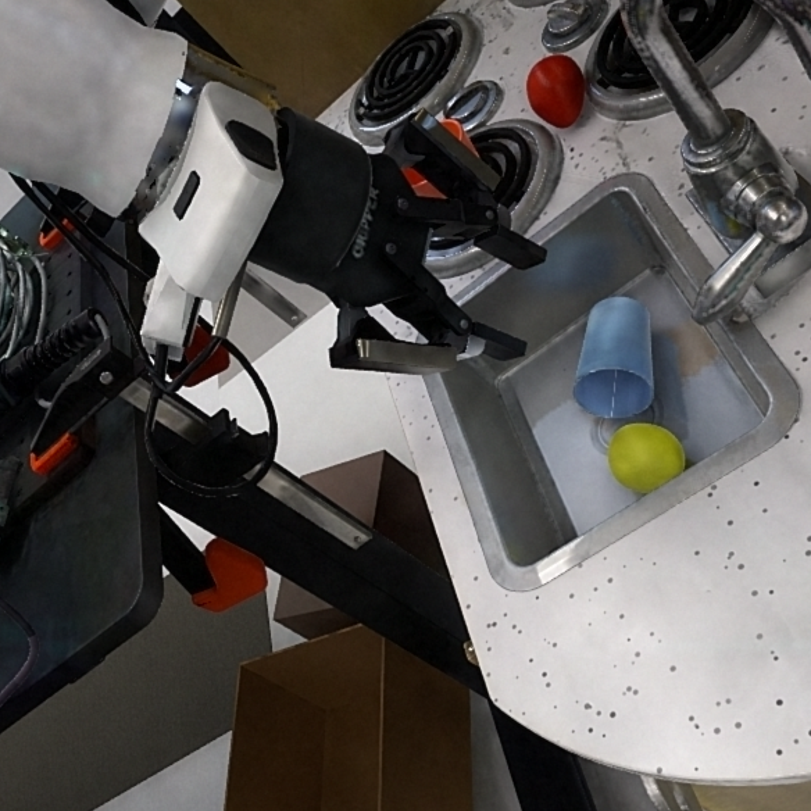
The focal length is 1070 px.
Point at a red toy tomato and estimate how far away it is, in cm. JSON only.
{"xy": [550, 93], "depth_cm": 73.4}
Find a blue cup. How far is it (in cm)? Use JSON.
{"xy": [611, 324], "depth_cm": 67.1}
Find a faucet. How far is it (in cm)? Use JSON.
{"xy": [649, 38], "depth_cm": 49.5}
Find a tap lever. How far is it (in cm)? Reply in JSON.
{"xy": [774, 213], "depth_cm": 52.4}
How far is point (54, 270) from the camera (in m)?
0.858
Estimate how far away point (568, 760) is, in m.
1.077
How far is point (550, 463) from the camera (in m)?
0.707
